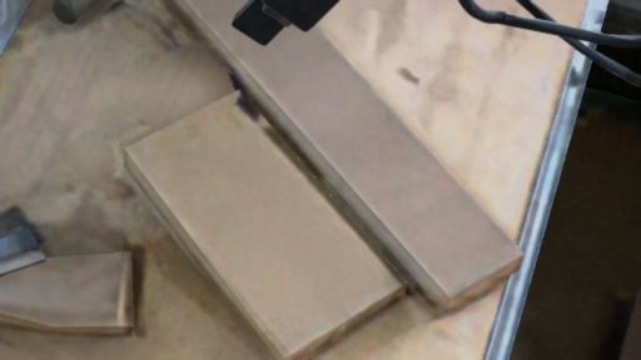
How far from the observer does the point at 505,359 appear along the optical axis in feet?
4.620

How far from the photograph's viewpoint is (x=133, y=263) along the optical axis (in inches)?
54.38

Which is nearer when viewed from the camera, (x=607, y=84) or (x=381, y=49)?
(x=381, y=49)

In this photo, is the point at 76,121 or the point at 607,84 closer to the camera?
the point at 76,121

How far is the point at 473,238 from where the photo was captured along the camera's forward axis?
1.405 metres

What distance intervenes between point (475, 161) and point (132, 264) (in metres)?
0.284

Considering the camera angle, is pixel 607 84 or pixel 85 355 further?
pixel 607 84

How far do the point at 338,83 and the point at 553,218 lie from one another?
41.22 inches

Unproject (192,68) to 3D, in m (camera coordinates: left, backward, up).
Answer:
(0.101, -1.517, 0.088)

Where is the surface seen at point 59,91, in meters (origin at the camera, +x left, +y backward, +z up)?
(0.201, -1.485, 0.068)

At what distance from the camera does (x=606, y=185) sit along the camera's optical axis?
8.339ft

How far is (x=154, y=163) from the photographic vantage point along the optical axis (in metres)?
1.421

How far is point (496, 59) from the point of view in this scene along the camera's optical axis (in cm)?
156.1

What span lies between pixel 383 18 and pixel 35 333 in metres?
0.425

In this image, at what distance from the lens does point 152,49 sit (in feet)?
5.008

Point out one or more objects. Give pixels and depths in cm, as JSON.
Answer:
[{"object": "short wooden block", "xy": [282, 269], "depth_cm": 136.7}, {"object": "small wooden block", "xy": [69, 300], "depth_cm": 133.6}, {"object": "long wooden block", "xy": [452, 236], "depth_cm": 140.4}]

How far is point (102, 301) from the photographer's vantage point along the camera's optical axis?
1.338 meters

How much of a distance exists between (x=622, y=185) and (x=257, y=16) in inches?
64.17
